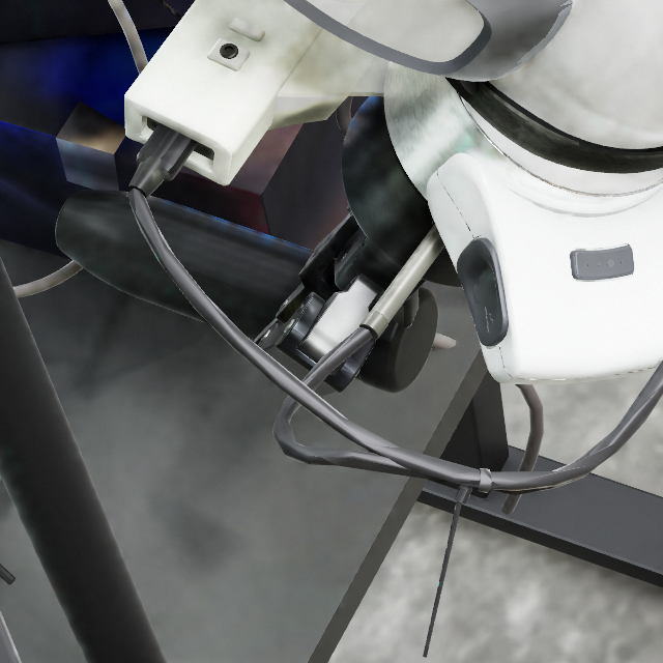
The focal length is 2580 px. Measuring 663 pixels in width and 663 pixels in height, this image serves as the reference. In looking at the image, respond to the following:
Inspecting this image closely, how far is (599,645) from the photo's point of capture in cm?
213.2

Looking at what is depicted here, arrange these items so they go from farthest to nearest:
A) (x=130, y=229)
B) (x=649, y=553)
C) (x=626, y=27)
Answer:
1. (x=649, y=553)
2. (x=130, y=229)
3. (x=626, y=27)

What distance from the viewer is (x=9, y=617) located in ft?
3.496

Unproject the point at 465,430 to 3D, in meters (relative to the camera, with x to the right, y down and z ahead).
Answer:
(0.107, 0.079, 2.057)

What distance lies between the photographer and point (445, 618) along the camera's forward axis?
216.6 cm

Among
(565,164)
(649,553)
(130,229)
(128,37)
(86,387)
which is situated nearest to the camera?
(565,164)

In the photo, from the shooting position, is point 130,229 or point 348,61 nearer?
point 348,61

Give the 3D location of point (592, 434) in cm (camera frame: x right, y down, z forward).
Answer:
(22.8, 9.0, 226.2)

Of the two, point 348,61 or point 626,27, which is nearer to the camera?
point 626,27

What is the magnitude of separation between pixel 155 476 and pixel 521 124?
41.0 cm

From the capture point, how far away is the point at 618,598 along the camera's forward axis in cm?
215.7

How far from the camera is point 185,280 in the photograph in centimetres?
73.7

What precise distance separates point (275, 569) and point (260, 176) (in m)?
0.162

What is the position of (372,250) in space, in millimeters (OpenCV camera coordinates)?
(13, -26, 833)

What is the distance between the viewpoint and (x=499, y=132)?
735mm

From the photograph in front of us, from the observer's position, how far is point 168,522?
1.084m

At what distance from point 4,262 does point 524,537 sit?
1.019 m

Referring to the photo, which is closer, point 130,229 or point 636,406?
point 636,406

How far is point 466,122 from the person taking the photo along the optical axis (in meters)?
0.745

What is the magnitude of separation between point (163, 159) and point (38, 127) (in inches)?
13.93

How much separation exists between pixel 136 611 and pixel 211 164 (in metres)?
0.215

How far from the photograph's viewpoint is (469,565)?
219.6 centimetres

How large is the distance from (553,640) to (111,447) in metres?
1.087
